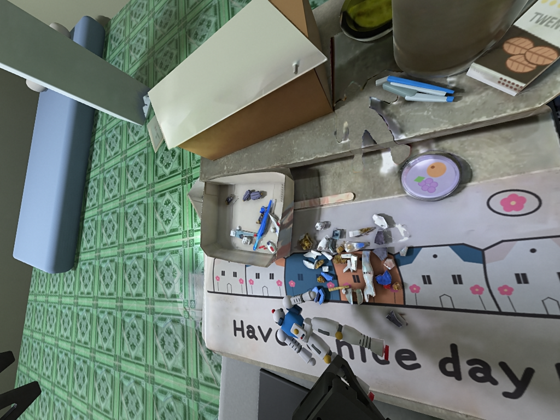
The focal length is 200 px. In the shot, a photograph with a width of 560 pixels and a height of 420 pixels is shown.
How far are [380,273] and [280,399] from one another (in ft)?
1.135

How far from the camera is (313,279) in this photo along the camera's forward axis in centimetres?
35.5

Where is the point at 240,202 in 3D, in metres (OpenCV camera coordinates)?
(-0.090, -0.017, 0.449)

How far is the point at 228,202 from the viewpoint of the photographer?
458mm

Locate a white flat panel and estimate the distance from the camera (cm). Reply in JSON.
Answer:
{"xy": [187, 104], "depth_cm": 37.1}

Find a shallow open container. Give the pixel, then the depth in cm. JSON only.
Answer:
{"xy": [234, 251], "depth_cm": 43.1}

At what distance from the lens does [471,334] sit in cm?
25.2

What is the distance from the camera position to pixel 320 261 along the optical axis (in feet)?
1.135

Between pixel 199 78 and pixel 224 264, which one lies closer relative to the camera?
pixel 199 78

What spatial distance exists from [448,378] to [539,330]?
118 mm

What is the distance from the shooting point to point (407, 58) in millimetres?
259

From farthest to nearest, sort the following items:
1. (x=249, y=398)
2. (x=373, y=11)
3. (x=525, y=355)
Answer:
1. (x=249, y=398)
2. (x=373, y=11)
3. (x=525, y=355)

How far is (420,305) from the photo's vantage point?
0.279m

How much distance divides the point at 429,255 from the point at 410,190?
3.78 inches

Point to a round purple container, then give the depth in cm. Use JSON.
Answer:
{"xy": [440, 169], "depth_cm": 27.5}

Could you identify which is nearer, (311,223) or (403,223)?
(403,223)

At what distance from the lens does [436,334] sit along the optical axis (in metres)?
0.268

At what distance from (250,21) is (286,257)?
1.320ft

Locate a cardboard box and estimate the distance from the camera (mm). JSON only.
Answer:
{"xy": [260, 114], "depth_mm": 324}

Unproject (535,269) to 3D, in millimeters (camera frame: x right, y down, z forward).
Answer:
(302, 71, 232)

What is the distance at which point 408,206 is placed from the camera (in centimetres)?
29.8
